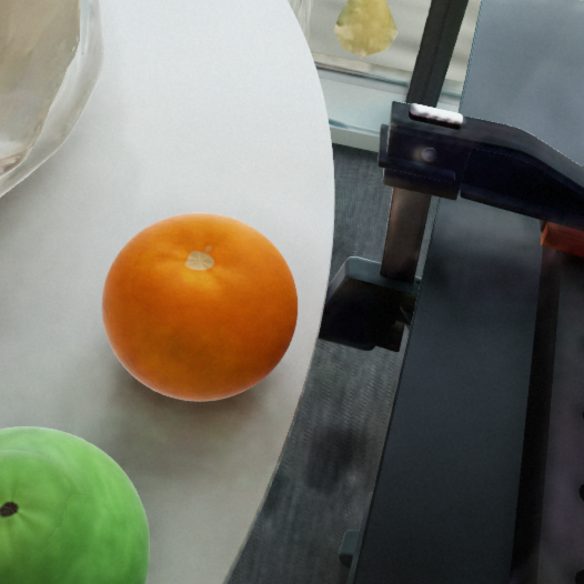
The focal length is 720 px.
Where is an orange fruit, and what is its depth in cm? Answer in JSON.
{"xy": [174, 296], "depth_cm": 24.7}
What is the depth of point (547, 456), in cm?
20.8
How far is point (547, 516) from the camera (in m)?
0.198
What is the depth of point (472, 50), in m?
0.341
